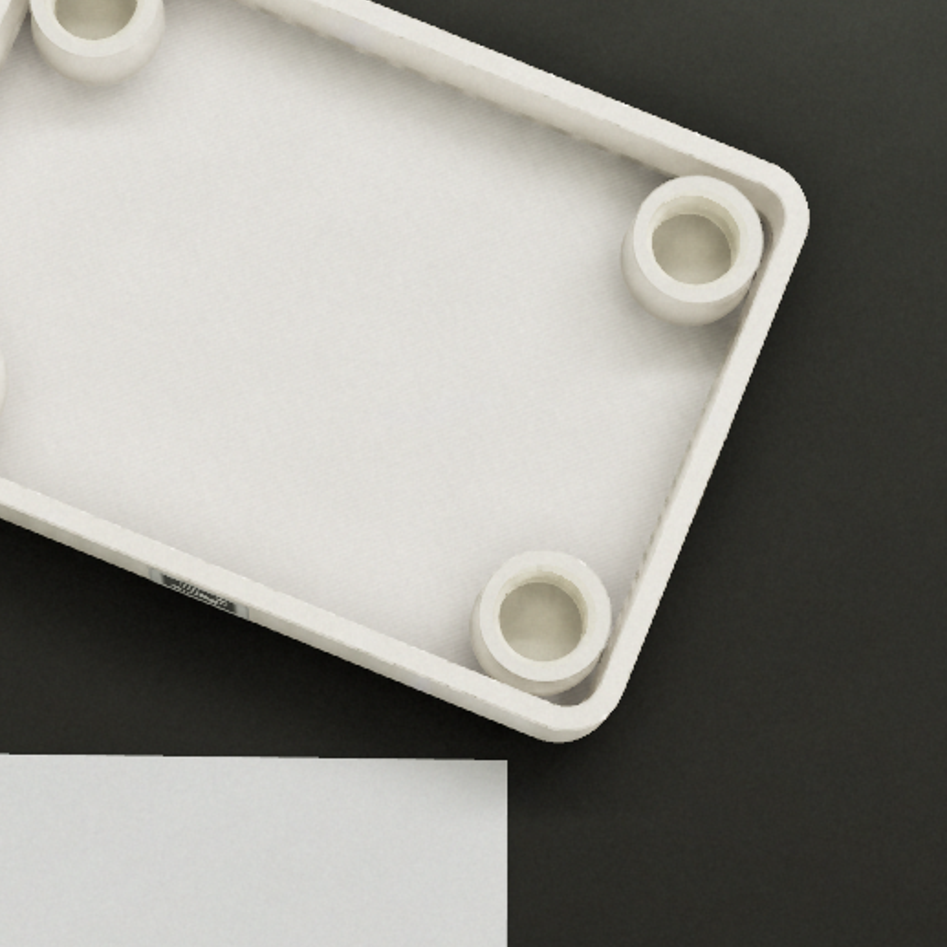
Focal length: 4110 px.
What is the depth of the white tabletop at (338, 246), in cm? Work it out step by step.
Physical size ≈ 15.4 cm
Edges: (195, 598), (429, 25)
Size in the image = √((429 − 195)² + (598 − 25)²) = 619 px
Distance = focal length × physical size / size in the image = 4110 × 15.4 / 619 = 102.3 cm
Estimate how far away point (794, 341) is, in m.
1.042
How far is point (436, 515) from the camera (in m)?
1.026
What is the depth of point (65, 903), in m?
1.016
